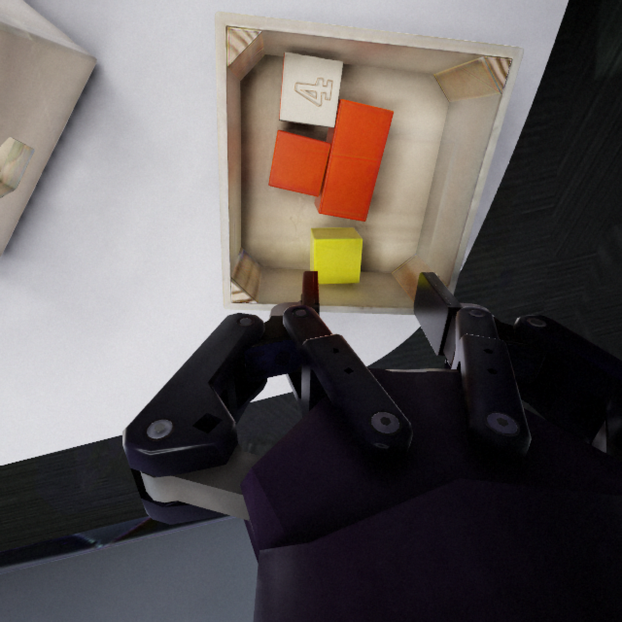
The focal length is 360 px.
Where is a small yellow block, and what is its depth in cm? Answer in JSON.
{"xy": [340, 254], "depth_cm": 22.0}
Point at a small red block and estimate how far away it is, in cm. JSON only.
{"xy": [307, 163], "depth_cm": 19.5}
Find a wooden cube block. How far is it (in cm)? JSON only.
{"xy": [316, 99], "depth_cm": 18.1}
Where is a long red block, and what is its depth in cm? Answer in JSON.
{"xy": [346, 190], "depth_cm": 20.3}
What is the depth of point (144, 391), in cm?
29.4
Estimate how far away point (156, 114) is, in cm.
20.7
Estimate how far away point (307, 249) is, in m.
0.246
